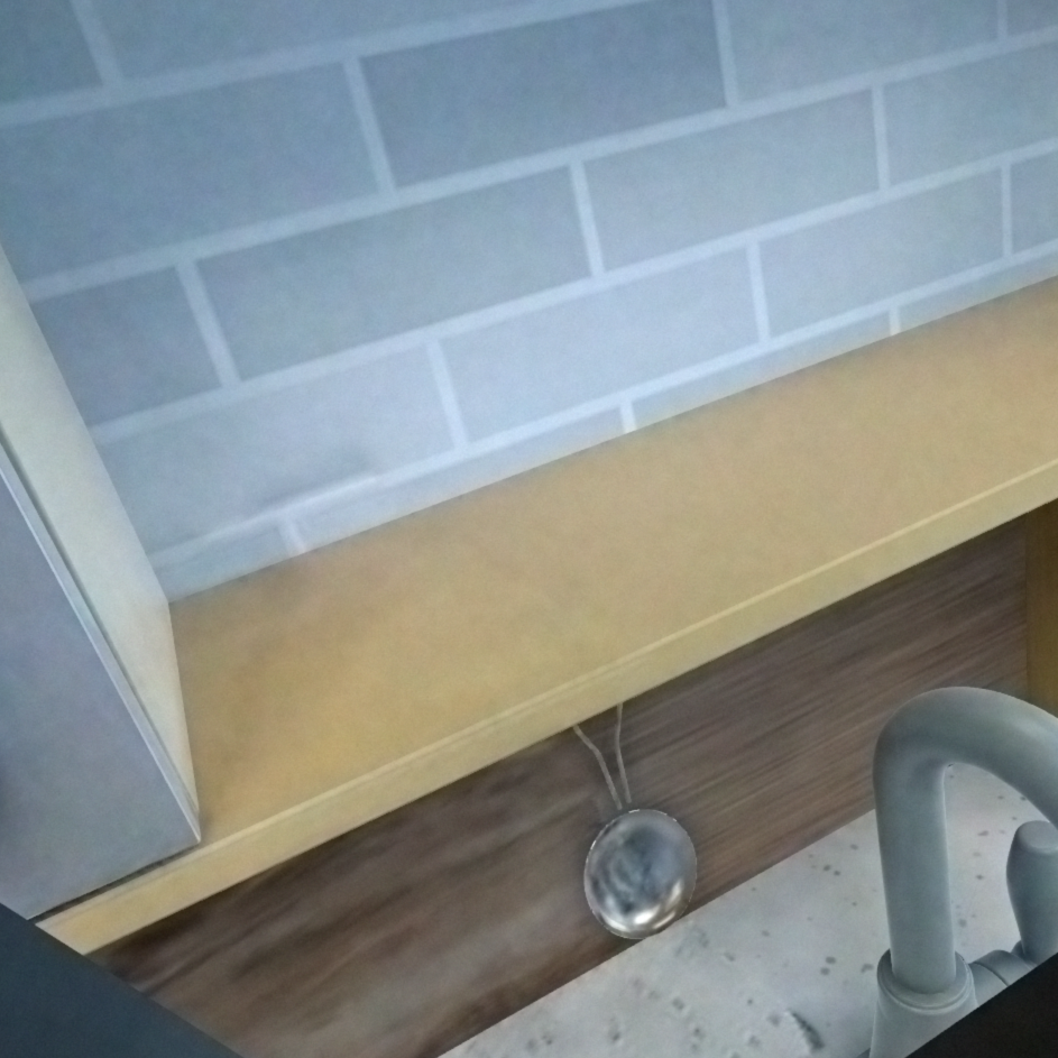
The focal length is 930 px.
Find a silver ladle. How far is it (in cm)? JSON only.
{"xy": [644, 866], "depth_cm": 39.9}
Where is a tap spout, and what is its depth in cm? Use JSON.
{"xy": [1036, 759], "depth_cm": 20.7}
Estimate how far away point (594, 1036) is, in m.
0.389
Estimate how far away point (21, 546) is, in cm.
13.2
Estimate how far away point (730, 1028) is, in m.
0.378
